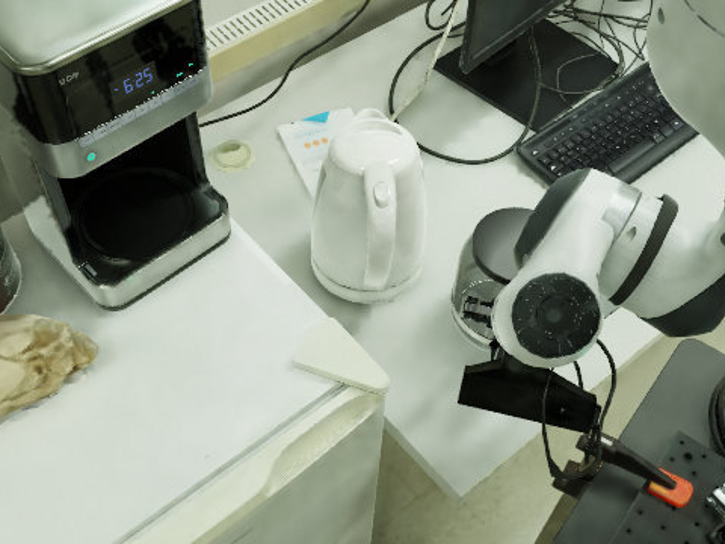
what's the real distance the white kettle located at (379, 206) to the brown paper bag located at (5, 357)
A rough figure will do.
0.5 m
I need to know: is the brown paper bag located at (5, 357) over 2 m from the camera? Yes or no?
No
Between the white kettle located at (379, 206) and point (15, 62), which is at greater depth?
The white kettle located at (379, 206)
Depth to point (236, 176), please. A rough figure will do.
1.3 m
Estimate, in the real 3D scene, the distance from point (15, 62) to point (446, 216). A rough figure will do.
0.7 m
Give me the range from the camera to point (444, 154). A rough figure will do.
1.3 m
